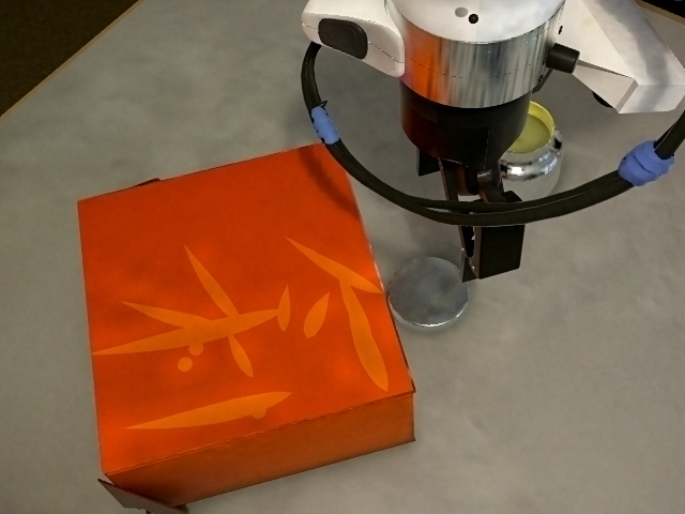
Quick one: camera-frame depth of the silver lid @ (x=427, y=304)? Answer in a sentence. The silver lid @ (x=427, y=304) has a depth from the camera of 63.7 cm.
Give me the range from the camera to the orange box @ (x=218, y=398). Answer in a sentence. The range from the camera to the orange box @ (x=218, y=398) is 51.3 cm.
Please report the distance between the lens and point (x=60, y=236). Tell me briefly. Looking through the camera, point (x=60, y=236) is about 71.3 cm away.
